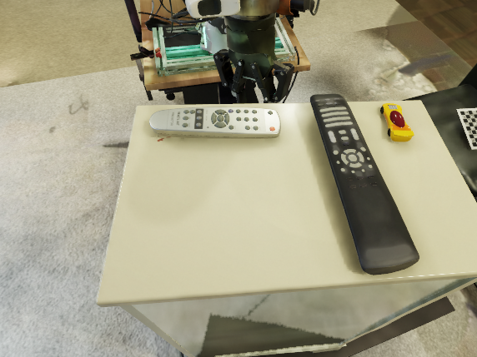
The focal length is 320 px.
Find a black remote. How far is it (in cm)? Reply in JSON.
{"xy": [342, 131], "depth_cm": 39.7}
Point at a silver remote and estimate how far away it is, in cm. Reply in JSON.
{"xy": [199, 124], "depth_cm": 39.9}
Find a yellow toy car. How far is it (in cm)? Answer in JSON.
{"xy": [403, 131], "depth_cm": 42.3}
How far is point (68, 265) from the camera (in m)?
1.392
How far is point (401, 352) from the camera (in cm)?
127.7
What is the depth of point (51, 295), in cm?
131.8
